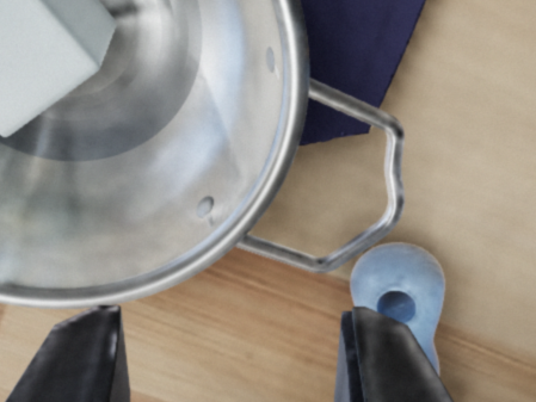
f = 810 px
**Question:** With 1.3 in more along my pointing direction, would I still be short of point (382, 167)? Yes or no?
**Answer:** Yes

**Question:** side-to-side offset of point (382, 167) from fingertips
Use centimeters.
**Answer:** Right by 3.5 cm

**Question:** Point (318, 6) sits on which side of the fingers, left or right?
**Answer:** Right

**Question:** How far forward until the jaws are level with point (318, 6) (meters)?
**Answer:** 0.048 m

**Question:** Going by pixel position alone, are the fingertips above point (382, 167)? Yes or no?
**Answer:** No

